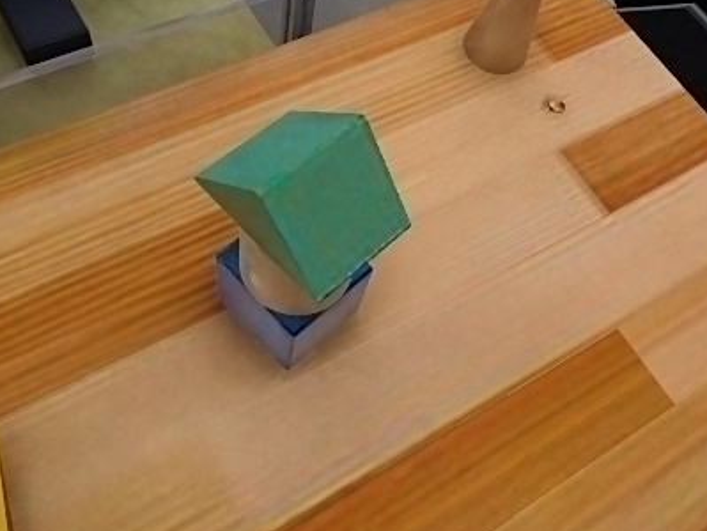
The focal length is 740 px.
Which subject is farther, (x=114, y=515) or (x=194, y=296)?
(x=194, y=296)

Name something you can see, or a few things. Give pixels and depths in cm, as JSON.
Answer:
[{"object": "blue cube", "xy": [271, 335], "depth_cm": 19.5}, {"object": "green block", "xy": [321, 216], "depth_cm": 14.9}]

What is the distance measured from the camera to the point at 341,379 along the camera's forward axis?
20.9 centimetres

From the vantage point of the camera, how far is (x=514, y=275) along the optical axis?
0.232 metres

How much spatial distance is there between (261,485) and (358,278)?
6.0 cm

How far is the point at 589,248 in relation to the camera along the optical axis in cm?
24.1

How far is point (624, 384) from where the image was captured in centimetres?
22.1

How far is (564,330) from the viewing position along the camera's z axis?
0.226 meters

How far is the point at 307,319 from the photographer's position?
0.605 feet

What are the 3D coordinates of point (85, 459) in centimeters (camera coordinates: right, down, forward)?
(-6.9, 5.0, 18.9)

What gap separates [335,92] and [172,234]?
7.6 centimetres

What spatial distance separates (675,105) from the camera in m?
0.274

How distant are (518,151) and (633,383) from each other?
8.6cm

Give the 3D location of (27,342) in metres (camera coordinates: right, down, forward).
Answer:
(-0.088, 0.021, 0.200)

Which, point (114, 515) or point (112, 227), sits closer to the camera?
point (114, 515)

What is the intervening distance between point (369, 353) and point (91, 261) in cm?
8.4

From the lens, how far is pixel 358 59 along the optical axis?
261mm

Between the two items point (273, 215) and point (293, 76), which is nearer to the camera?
point (273, 215)
